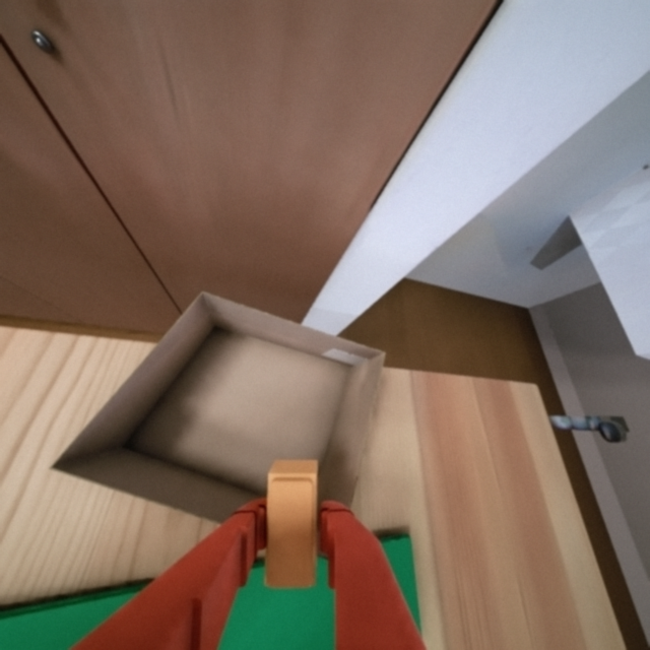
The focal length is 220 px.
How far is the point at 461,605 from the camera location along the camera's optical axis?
0.530ft

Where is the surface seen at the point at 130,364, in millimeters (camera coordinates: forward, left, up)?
(149, 133, -27)

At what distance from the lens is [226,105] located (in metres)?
0.19

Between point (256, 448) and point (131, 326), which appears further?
point (131, 326)

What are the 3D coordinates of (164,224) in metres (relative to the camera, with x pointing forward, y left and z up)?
(0.309, 0.227, 0.141)

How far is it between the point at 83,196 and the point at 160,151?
0.14 metres

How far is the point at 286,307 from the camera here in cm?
53.6

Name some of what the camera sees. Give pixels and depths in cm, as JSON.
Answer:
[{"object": "cupboard", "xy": [15, 297], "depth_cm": 53.0}]

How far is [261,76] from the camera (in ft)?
0.56

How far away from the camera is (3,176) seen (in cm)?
25.0

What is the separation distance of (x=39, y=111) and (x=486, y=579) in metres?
0.55

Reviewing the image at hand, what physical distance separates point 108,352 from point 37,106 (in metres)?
0.24

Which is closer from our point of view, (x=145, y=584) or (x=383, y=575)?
(x=383, y=575)

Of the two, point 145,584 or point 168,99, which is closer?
point 145,584

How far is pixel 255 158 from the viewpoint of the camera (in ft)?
0.74

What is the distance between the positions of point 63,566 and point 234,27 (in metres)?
0.33

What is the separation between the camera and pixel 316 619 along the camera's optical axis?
127mm

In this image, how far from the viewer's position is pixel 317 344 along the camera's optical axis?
0.16 m
